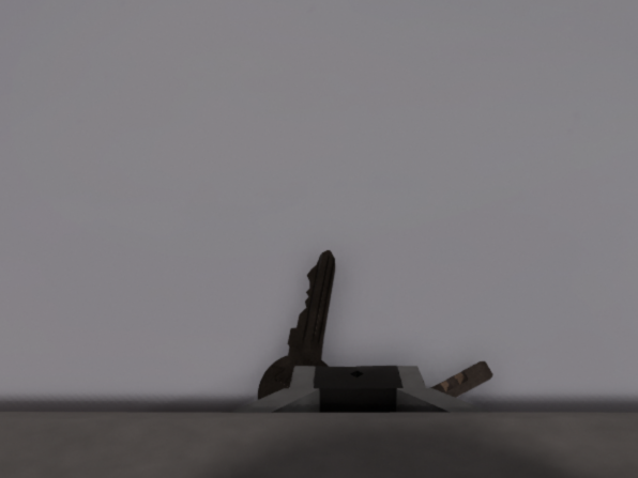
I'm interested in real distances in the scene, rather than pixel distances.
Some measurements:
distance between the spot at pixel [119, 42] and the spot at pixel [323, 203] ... 8.7 centimetres
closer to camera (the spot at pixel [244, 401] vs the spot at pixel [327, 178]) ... The spot at pixel [244, 401]
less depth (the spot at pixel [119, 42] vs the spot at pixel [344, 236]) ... The spot at pixel [344, 236]
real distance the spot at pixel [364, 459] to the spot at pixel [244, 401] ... 7.9 centimetres
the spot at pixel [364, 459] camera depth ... 8.0 centimetres
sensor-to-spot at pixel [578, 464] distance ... 7.8 centimetres
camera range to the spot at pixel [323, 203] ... 17.5 centimetres
